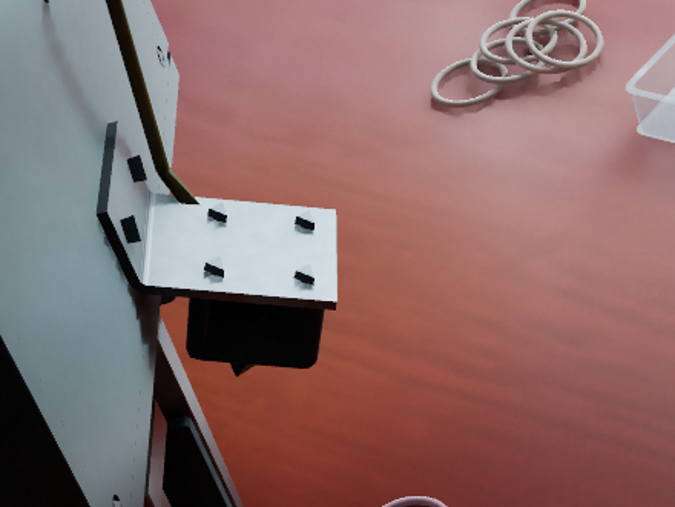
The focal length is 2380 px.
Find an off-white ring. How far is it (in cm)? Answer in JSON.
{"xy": [594, 56], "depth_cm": 60.2}
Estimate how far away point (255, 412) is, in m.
0.536
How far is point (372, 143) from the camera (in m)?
0.605
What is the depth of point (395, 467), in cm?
50.9
